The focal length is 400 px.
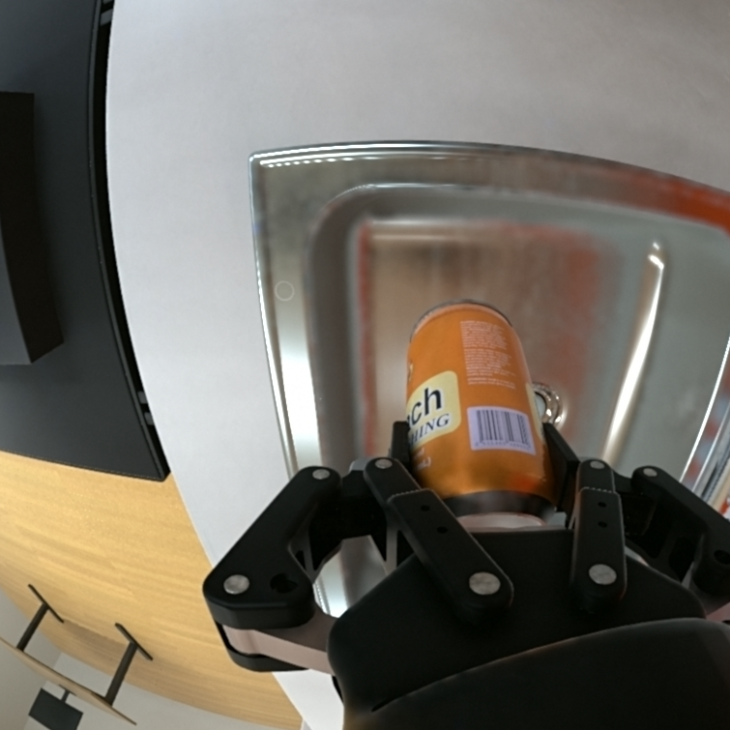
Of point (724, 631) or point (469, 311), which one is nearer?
point (724, 631)

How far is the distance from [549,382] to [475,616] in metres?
0.344

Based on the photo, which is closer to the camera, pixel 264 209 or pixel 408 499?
pixel 408 499

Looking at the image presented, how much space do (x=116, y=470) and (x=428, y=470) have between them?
430 mm

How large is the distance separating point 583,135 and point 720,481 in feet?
0.996

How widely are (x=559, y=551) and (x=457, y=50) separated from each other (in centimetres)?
23.3

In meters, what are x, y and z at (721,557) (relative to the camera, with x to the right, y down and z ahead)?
(0.089, 0.048, 0.064)

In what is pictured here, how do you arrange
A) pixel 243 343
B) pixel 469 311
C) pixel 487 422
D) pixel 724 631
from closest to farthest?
1. pixel 724 631
2. pixel 487 422
3. pixel 469 311
4. pixel 243 343

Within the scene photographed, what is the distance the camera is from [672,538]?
0.282 feet

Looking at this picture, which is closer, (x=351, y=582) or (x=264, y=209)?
(x=264, y=209)

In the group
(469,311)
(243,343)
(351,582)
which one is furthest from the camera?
(351,582)

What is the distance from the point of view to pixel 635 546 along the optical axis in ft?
0.333

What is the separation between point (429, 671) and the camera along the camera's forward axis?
53 mm

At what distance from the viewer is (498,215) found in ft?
0.965

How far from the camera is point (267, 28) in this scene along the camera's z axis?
0.173 m

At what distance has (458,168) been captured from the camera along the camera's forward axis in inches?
7.72

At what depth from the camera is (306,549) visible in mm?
98

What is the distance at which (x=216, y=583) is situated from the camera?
0.071 metres

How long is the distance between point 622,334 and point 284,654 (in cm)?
38.3

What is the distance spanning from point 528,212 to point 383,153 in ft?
0.485

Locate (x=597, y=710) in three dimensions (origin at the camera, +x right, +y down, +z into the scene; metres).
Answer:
(0.021, 0.033, 0.023)

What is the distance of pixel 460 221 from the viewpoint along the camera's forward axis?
30.7 centimetres

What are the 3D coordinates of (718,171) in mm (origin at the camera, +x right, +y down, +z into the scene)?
(220, -130, 164)
